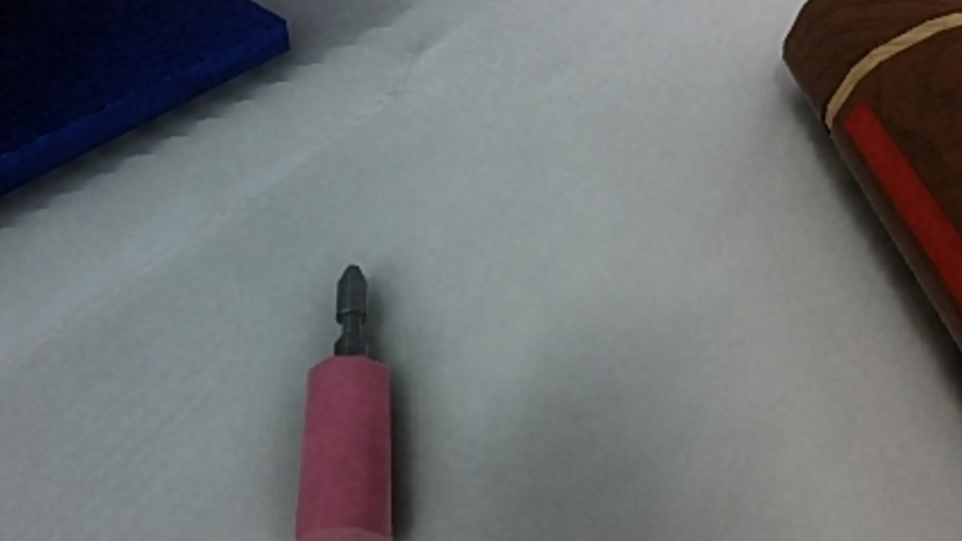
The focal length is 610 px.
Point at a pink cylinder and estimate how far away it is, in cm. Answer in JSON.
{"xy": [346, 503], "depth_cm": 10.0}
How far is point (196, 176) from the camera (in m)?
0.174
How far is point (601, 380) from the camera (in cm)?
13.3
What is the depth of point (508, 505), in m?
0.116
